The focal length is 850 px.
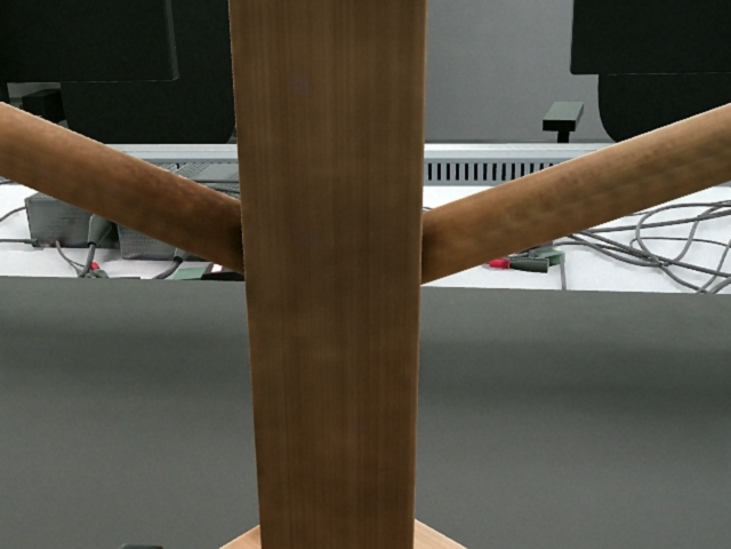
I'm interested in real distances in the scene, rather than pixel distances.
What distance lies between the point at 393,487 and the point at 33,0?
1350mm

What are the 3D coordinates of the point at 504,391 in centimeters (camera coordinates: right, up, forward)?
(9.7, -8.2, 58.8)

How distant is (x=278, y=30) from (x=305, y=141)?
14 mm

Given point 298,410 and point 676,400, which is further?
point 676,400

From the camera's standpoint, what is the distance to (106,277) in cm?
84.0

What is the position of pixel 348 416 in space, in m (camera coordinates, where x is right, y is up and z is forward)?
(-0.002, -0.021, 0.124)

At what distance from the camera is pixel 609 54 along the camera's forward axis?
121.0 cm

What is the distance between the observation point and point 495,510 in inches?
18.16

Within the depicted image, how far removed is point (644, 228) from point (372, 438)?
863mm

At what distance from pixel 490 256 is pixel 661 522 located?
14.91 inches

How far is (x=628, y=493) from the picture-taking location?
47.2cm

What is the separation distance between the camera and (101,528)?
457 millimetres

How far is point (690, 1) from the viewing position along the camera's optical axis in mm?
1172

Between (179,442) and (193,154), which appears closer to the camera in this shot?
(179,442)

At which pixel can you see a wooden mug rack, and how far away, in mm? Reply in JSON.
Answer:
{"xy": [305, 150], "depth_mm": 109}

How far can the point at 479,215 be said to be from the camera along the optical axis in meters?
0.120

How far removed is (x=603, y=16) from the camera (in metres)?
1.194

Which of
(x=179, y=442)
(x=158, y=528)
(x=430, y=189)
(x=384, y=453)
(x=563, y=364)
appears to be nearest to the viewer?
(x=384, y=453)
